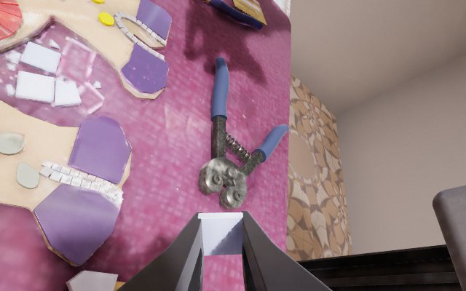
### How far is the mosaic board located at 41,182 from where the picture was taken?
15.7 centimeters

### Find the left/right offset of the blue handled tile nippers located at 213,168 relative to the tips of the gripper.
Left: 0.9 centimeters

### Side of the mosaic board located at 41,182 with respect to the end effector: left or right?
Left

### how far is the blue handled tile nippers in front of gripper along the direction its pointing
12.0 centimeters

